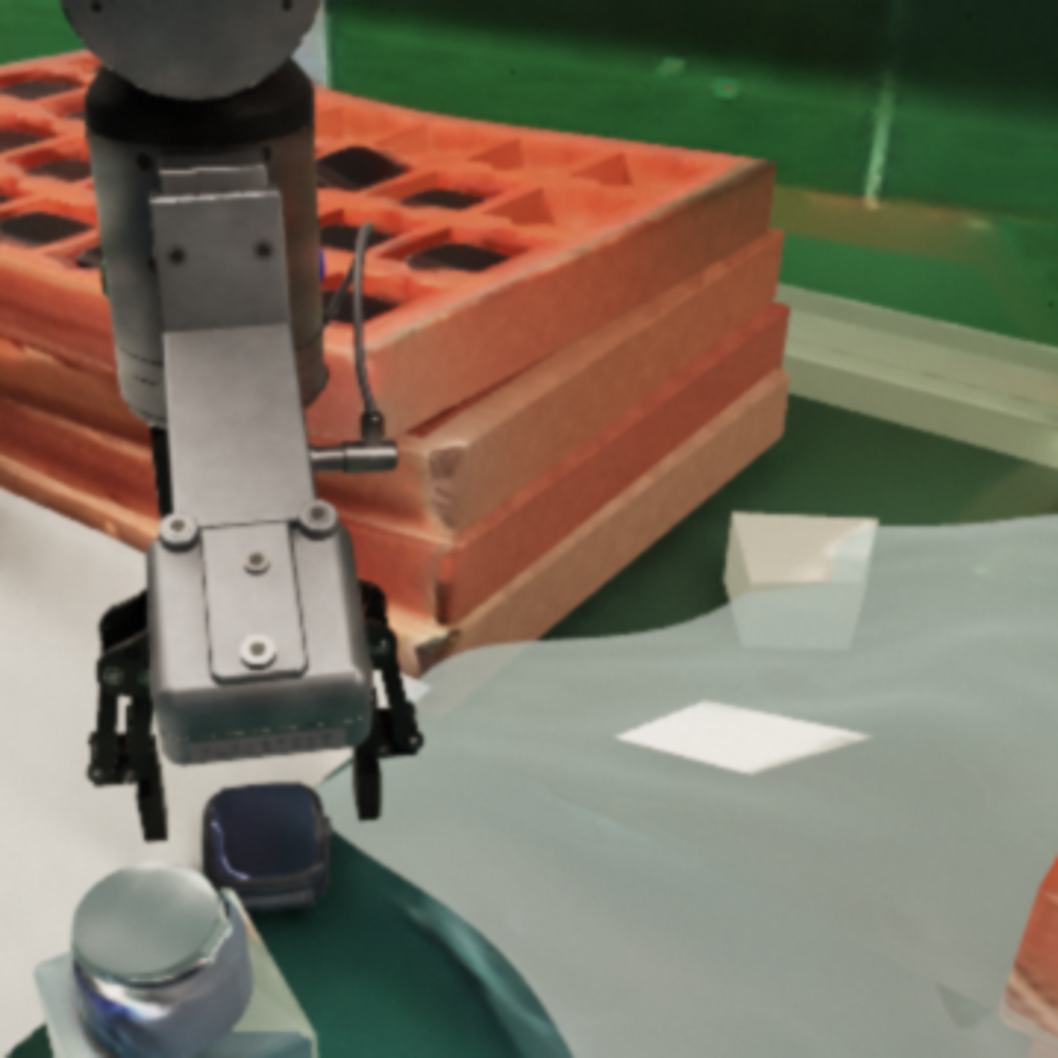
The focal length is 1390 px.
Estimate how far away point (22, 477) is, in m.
0.69
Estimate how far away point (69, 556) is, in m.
0.64
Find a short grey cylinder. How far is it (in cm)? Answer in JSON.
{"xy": [171, 1000], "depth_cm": 29.9}
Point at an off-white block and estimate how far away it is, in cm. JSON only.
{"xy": [765, 536], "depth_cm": 63.6}
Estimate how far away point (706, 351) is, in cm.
69.5
